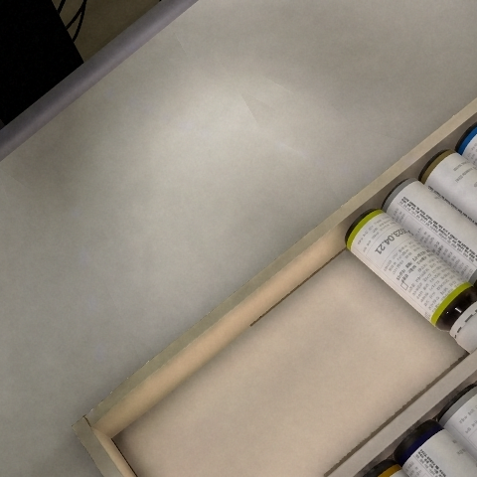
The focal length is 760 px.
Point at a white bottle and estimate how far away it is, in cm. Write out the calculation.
Location: (444, 294)
Edges: (355, 218), (462, 313)
Apparent span = √((462 - 355)² + (313 - 218)²) = 143 px
Real span ≈ 6.3 cm
Depth = focal length × real span / apparent span = 760 × 6.3 / 143 = 33.5 cm
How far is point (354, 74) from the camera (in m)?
0.42
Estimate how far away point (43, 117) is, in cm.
45.9
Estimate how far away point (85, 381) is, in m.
0.37
